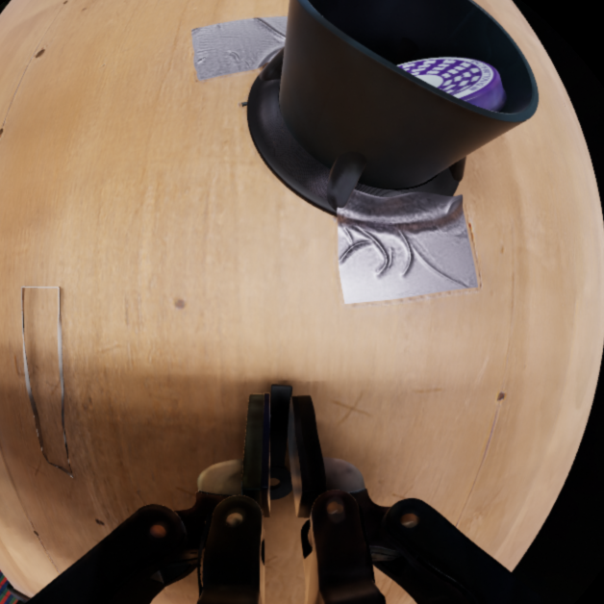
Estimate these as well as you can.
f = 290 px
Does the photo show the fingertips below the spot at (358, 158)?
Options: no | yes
yes
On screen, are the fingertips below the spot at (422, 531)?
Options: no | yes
no
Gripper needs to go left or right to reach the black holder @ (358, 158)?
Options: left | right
right
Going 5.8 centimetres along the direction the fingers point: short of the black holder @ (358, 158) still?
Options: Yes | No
No
